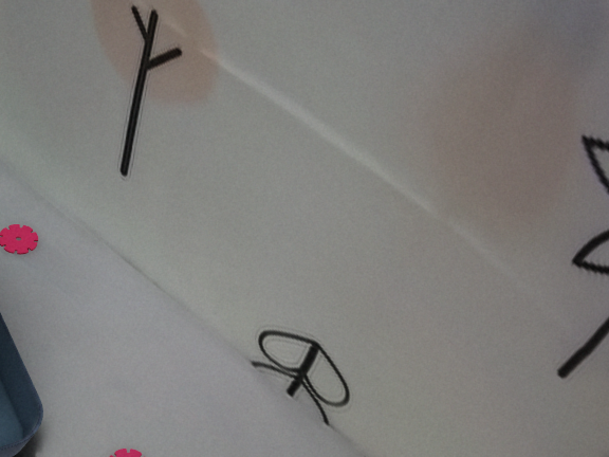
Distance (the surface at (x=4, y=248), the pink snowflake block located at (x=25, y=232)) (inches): 1.0
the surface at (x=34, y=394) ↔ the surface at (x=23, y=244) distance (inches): 7.1
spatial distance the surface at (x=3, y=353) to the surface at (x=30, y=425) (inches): 2.5
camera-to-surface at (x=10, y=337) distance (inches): 32.3
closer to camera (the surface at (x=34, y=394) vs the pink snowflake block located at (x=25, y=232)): surface at (x=34, y=394)
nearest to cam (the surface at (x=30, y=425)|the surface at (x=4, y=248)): surface at (x=30, y=425)
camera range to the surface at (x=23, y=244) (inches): 36.7
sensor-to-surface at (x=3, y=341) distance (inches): 32.6
